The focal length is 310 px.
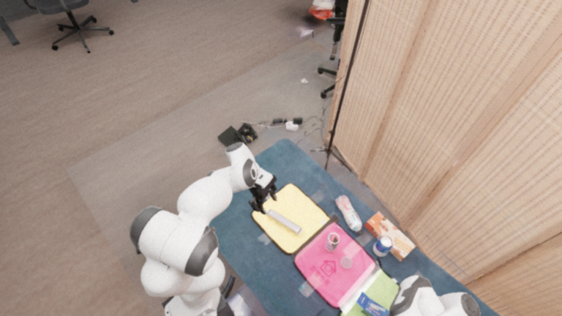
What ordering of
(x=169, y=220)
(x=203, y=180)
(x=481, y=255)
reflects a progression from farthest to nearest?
(x=481, y=255), (x=203, y=180), (x=169, y=220)

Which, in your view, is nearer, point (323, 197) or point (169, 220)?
point (169, 220)

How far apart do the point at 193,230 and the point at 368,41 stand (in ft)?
4.912

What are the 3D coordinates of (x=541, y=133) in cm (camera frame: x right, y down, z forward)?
(98.0, -9.2, 117.7)

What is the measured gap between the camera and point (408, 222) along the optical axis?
2168 mm

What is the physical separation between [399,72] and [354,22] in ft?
1.343

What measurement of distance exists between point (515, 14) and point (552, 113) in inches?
14.87

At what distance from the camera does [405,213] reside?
2.177 metres

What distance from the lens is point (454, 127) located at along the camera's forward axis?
1532mm

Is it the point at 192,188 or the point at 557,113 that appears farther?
the point at 557,113

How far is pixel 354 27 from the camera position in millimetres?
1818

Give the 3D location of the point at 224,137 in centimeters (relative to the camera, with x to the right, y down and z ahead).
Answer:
(-48.7, -17.9, 269.3)

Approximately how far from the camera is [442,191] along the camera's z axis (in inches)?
69.99

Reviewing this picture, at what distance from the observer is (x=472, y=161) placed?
4.977 ft

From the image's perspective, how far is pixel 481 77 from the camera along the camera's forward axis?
130.7cm

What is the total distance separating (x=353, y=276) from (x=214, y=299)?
1.971 feet

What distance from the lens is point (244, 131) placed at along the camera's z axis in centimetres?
276.4
